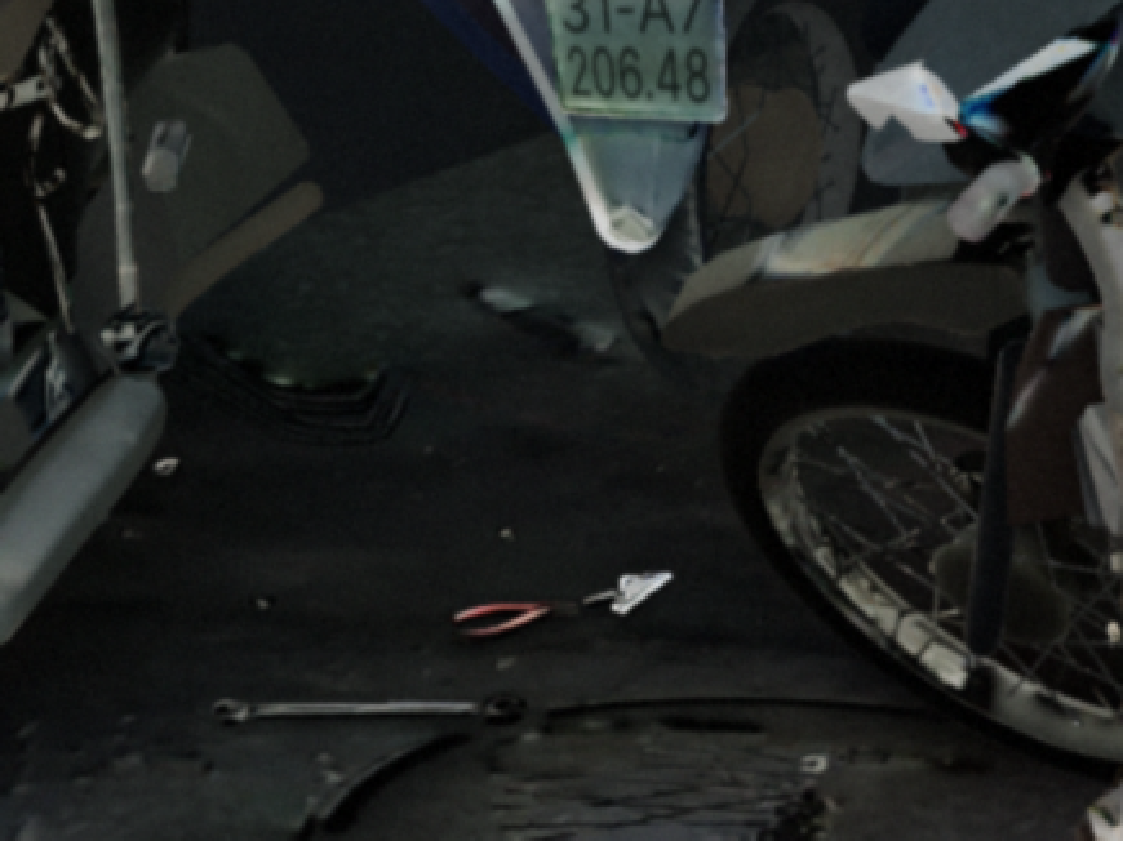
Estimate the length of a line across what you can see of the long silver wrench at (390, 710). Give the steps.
Real span ~ 26.9 cm
Opposite edges: (212, 710), (503, 710)
Span in pixels = 503 - 212 = 291 px
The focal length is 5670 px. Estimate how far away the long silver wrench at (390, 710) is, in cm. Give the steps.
Distance = focal length * real span / span in pixels = 5670 * 26.9 / 291 = 524.1 cm
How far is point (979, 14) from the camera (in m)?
3.894
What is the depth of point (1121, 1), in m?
3.957
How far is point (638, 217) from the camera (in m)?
5.043
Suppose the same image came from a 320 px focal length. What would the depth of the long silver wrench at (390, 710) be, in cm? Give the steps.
Distance = focal length * real span / span in pixels = 320 * 26.9 / 291 = 29.6 cm
